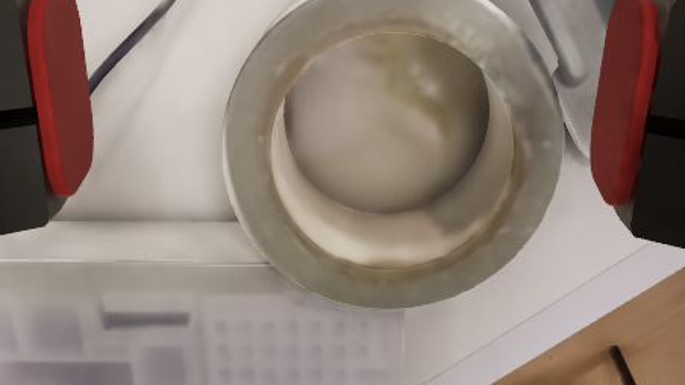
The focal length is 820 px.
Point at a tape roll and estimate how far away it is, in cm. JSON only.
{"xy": [353, 266], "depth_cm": 26.8}
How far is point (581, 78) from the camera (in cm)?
28.0
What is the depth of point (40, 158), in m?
0.135
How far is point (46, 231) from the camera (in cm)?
31.2
